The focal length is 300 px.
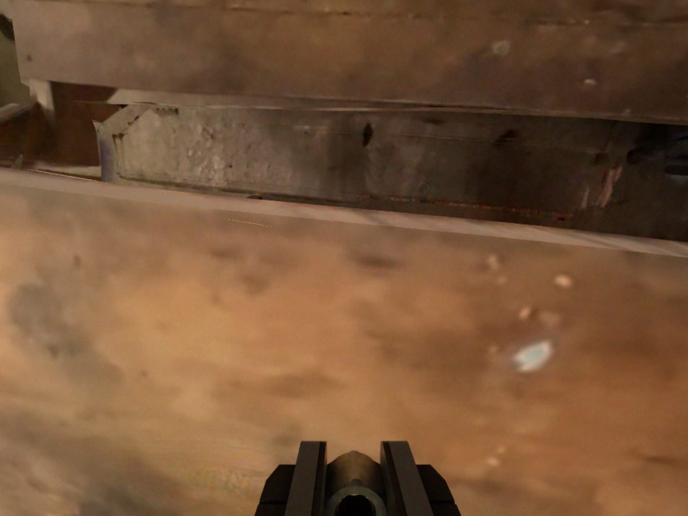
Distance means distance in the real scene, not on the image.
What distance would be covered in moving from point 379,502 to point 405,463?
11 millimetres

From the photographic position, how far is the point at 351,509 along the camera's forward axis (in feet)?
0.26

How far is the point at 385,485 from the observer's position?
0.07 m

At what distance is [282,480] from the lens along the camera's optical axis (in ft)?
0.23

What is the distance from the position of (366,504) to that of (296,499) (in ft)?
0.09

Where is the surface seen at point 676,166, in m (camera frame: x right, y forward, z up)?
(0.686, 0.620, 0.194)

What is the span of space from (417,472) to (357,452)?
1.8cm

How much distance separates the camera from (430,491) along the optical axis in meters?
0.07

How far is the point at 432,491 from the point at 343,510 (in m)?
0.02

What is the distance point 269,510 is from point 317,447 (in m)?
0.02

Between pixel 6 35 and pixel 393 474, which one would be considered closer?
pixel 393 474

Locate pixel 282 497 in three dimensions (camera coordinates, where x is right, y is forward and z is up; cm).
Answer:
(-1.4, 6.7, -5.2)

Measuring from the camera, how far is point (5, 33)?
75.2cm

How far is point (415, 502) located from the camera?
0.06 metres

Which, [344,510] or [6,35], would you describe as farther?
[6,35]

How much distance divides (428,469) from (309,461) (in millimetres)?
29

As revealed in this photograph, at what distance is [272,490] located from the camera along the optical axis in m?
0.07

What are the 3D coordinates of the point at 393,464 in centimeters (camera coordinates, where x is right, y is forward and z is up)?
(1.1, 7.1, -4.7)

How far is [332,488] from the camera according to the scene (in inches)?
2.87

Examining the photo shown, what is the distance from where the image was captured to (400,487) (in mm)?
65
